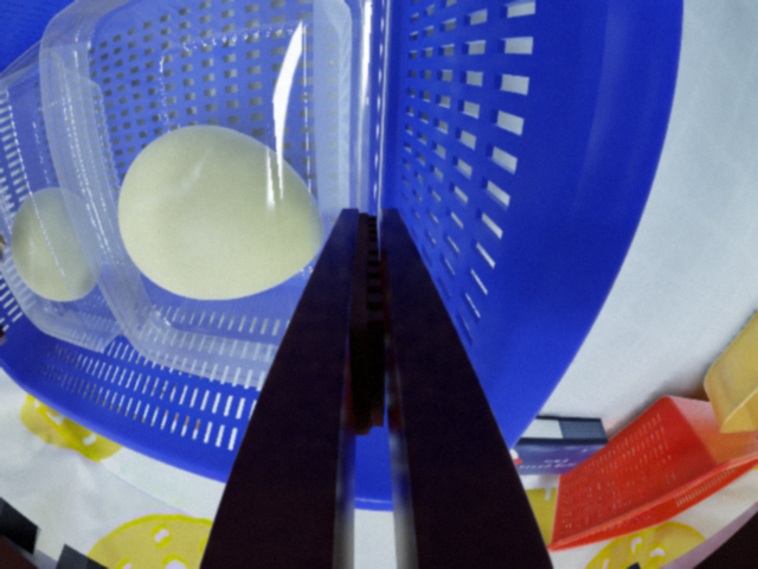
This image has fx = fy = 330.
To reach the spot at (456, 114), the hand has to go right.
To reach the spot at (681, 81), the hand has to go right.
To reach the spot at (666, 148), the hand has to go right.
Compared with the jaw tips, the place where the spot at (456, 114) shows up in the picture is higher.
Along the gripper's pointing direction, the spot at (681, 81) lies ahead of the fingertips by 2.2 inches.
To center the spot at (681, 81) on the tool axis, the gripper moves 6.3 inches right and 3.1 inches up.
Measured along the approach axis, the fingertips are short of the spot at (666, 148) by 2.4 inches.
